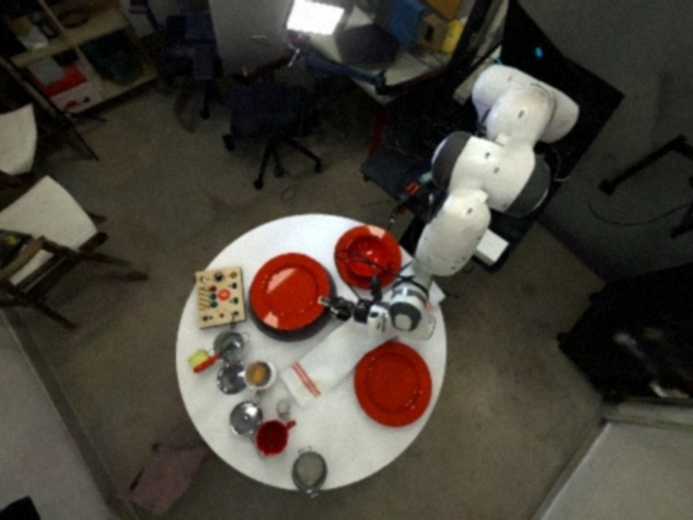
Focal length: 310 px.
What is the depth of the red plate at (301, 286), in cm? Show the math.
Actual span ≈ 25.2 cm
Opposite edges: (251, 291), (329, 291)
Span in the image = 329 − 251 = 78 px
Depth = focal length × actual span ÷ span in the image = 310 × 25.2 ÷ 78 = 100.2 cm
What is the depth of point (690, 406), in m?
1.381
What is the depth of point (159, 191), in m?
2.014
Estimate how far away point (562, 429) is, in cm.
171.2
